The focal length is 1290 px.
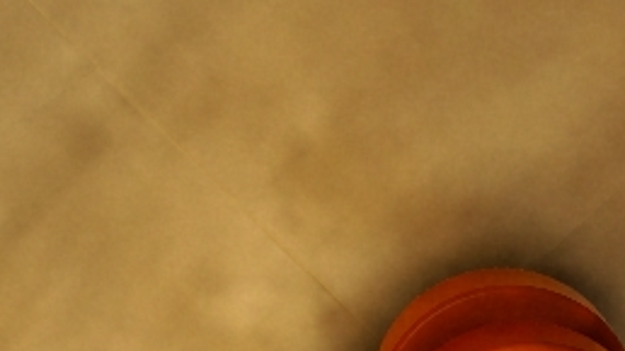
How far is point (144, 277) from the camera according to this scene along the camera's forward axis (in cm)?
18.8

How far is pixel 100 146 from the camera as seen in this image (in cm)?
18.4

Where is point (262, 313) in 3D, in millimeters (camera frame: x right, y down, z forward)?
(-7, 20, 190)

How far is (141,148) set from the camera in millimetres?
184

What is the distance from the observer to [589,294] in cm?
19.0

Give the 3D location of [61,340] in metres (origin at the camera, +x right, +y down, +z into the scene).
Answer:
(-0.037, 0.025, 0.190)

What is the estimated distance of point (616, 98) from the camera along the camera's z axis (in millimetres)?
184

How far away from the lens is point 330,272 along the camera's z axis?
189 millimetres

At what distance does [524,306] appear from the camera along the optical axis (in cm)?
17.9

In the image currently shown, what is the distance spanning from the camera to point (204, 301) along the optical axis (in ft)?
0.621

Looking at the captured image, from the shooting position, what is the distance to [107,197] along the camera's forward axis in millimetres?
186

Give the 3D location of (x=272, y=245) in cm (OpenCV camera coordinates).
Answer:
(-0.6, 1.0, 18.8)
